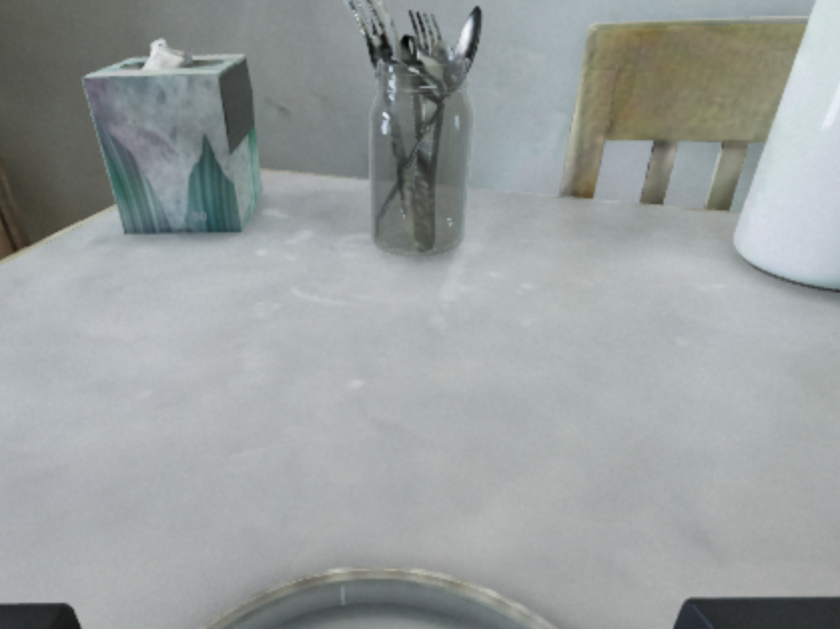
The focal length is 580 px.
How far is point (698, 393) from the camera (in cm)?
31.2
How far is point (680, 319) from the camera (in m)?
0.375
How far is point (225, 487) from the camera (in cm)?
26.7
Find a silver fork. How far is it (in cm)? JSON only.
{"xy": [377, 49], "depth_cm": 41.6}
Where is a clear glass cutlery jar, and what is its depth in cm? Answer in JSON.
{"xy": [420, 187], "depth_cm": 42.4}
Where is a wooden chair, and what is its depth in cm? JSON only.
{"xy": [618, 75], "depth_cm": 53.8}
